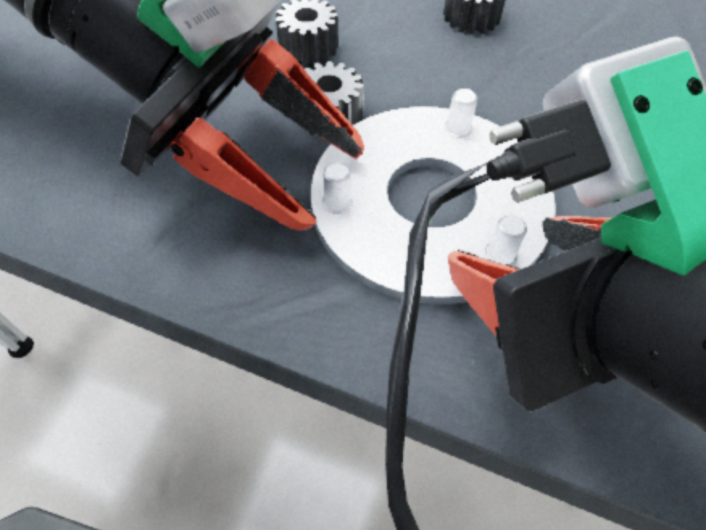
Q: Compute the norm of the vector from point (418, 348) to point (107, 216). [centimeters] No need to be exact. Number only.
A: 19
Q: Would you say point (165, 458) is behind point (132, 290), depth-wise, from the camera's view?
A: Yes
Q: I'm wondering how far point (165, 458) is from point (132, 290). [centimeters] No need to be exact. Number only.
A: 97
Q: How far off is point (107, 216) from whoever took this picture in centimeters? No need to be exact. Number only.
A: 32
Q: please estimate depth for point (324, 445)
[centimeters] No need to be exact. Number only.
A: 116
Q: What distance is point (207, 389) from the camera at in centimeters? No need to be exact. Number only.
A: 123
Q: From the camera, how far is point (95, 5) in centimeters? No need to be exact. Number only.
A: 25
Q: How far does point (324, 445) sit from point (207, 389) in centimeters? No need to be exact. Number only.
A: 28
